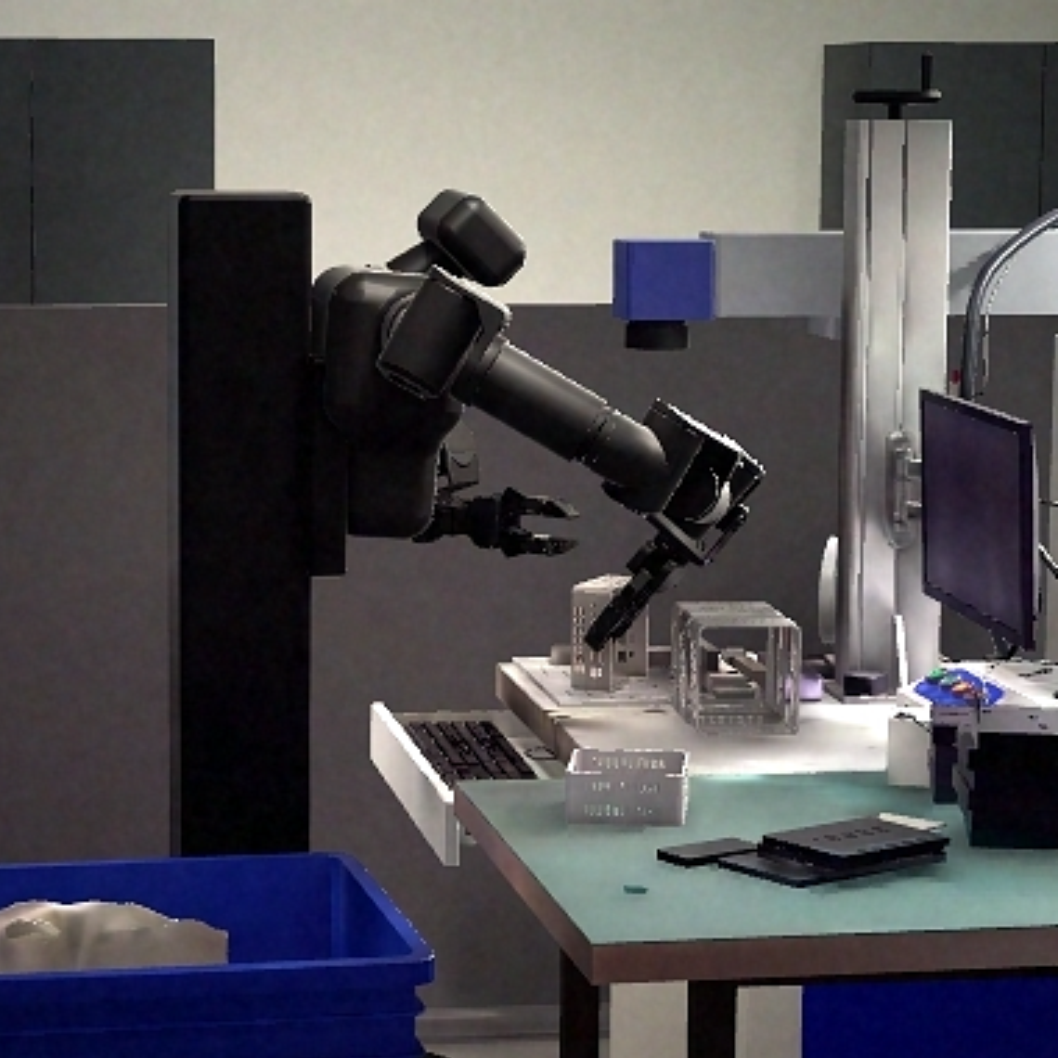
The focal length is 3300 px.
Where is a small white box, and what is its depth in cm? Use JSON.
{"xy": [911, 761], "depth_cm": 380.0}
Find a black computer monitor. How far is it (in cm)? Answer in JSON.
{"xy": [961, 438], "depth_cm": 411.7}
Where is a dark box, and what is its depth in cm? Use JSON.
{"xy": [1028, 741], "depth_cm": 342.9}
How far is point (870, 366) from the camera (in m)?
4.332
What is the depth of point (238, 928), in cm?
378.4
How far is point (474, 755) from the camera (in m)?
4.265
